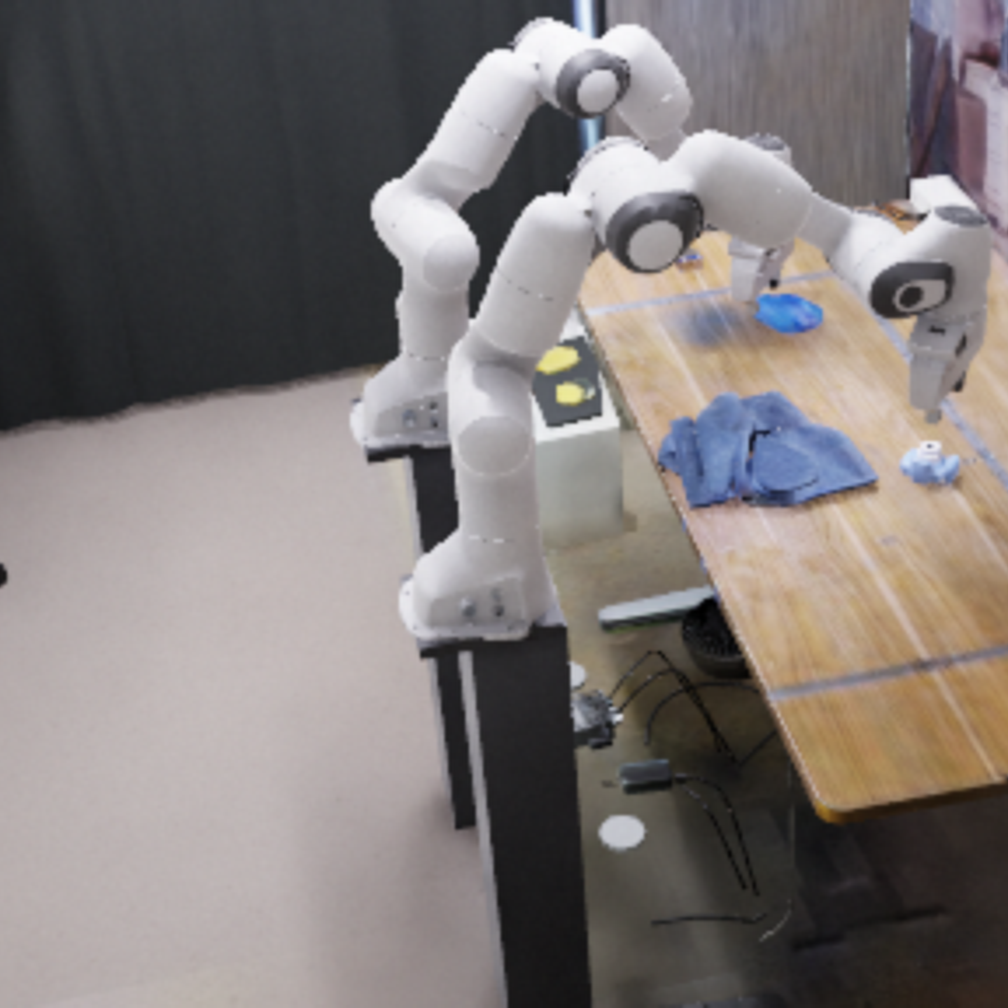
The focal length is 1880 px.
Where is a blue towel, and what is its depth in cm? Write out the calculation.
Position in the image: (726, 432)
Edge pixels: (658, 453), (857, 446)
Apparent size = √((857 - 658)² + (453 - 446)²) = 199 px
Actual size ≈ 29.8 cm
Depth = focal length · actual size / apparent size = 1880 · 29.8 / 199 = 281.5 cm
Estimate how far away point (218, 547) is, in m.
4.354
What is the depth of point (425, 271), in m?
2.796
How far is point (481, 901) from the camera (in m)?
3.383
